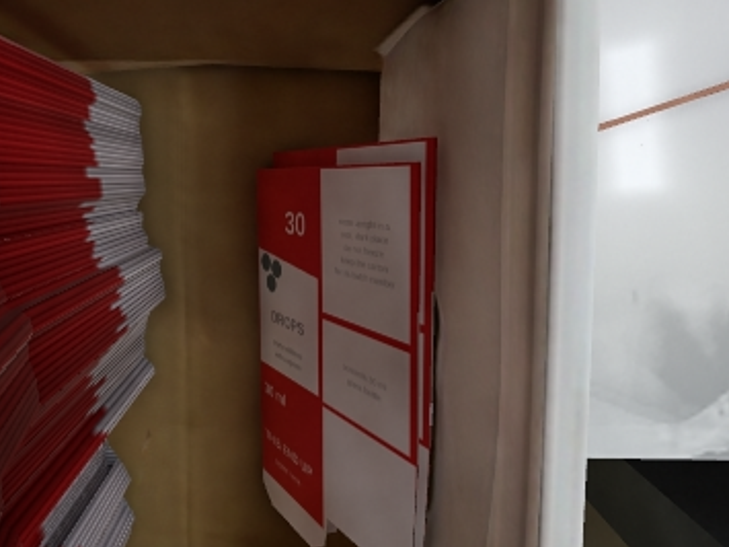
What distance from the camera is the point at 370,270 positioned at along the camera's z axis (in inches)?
7.61

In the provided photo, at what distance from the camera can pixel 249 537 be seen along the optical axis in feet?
0.944

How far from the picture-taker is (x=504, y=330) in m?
0.140

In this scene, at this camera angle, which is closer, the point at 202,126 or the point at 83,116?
the point at 83,116

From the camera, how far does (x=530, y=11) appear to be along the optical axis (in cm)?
11.3

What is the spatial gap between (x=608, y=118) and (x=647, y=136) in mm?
21

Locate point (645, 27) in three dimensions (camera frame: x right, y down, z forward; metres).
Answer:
(0.135, -0.128, 0.268)

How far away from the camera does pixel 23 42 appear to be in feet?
0.594

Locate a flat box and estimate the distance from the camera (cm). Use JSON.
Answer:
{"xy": [339, 233], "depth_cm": 20.4}

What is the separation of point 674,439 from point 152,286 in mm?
283

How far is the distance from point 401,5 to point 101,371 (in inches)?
7.44

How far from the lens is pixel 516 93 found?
0.123 metres

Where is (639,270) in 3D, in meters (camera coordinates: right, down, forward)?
(0.133, -0.007, 0.292)

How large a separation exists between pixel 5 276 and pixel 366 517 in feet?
0.539

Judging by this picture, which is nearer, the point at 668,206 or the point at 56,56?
the point at 56,56

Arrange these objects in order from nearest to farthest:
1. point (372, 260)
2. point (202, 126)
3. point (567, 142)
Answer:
1. point (567, 142)
2. point (372, 260)
3. point (202, 126)

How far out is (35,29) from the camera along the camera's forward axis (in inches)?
6.75

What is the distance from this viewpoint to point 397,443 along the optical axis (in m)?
0.196
